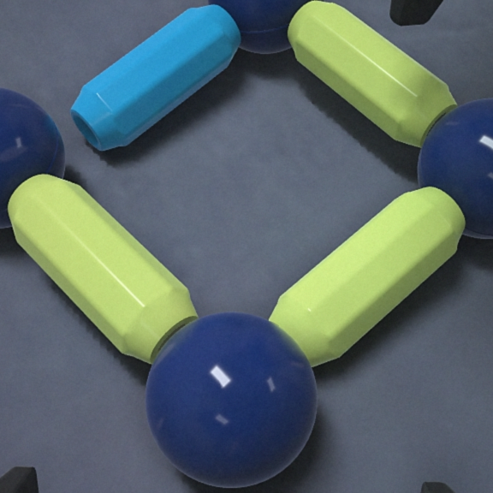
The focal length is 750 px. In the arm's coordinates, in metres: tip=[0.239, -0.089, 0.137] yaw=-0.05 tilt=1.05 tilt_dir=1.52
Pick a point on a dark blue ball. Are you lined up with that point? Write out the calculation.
Dark blue ball: at (255, 423)
Going straight down, the gripper lands: below the image
Gap right in the image ≈ 0.004 m
Gap up in the image ≈ 0.019 m
Image right, in the arm's axes = (cos(yaw), sin(yaw)) = (cos(-0.05), sin(-0.05)) = (0.999, -0.050)
Image up, in the arm's axes = (-sin(yaw), cos(yaw)) = (0.050, 0.999)
Move = gap right × image right + gap up × image up = 0.004 × (0.999, -0.050) + 0.019 × (0.050, 0.999) = (0.005, 0.019) m
Goal = tip + move = (0.239, -0.089) + (0.005, 0.019) = (0.244, -0.070) m
Distance to move = √(0.005² + 0.019²) = 0.01965 m
Lined up (within 0.02 m)? 0.01965 < 0.02, so yes
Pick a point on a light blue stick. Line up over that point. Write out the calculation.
Light blue stick: at (172, 52)
Going straight down, the gripper lands: below the image
Gap right in the image ≈ -0.020 m
Gap up in the image ≈ 0.125 m
Image right, in the arm's axes = (cos(yaw), sin(yaw)) = (cos(-0.05), sin(-0.05)) = (0.999, -0.050)
Image up, in the arm's axes = (-sin(yaw), cos(yaw)) = (0.050, 0.999)
Move = gap right × image right + gap up × image up = -0.020 × (0.999, -0.050) + 0.125 × (0.050, 0.999) = (-0.014, 0.126) m
Goal = tip + move = (0.239, -0.089) + (-0.014, 0.126) = (0.225, 0.037) m
Distance to move = √((-0.014)² + 0.126²) = 0.127 m
Lined up before the move (within 0.02 m)? 0.127 ≥ 0.02, so no
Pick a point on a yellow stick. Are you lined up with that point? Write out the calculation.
Yellow stick: at (89, 255)
Going straight down, the gripper lands: below the image
Gap right in the image ≈ -0.032 m
Gap up in the image ≈ 0.055 m
Image right, in the arm's axes = (cos(yaw), sin(yaw)) = (cos(-0.05), sin(-0.05)) = (0.999, -0.050)
Image up, in the arm's axes = (-sin(yaw), cos(yaw)) = (0.050, 0.999)
Move = gap right × image right + gap up × image up = -0.032 × (0.999, -0.050) + 0.055 × (0.050, 0.999) = (-0.029, 0.057) m
Goal = tip + move = (0.239, -0.089) + (-0.029, 0.057) = (0.210, -0.032) m
Distance to move = √((-0.029)² + 0.057²) = 0.064 m
Lined up (within 0.02 m)? 0.064 ≥ 0.02, so no
